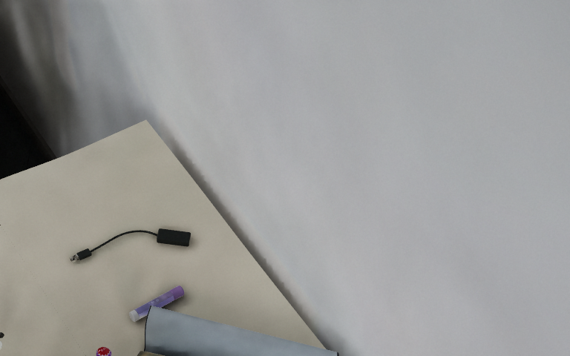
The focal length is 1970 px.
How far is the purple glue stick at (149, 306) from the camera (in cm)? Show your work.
Real size ≈ 9.4 cm
Edges: (130, 317), (172, 294)
Apparent size = √((172 − 130)² + (317 − 294)²) = 48 px
Depth = focal length × real size ÷ apparent size = 1970 × 9.4 ÷ 48 = 385.8 cm
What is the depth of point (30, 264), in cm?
389.7
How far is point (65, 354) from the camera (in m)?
3.767
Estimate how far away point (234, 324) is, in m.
3.830
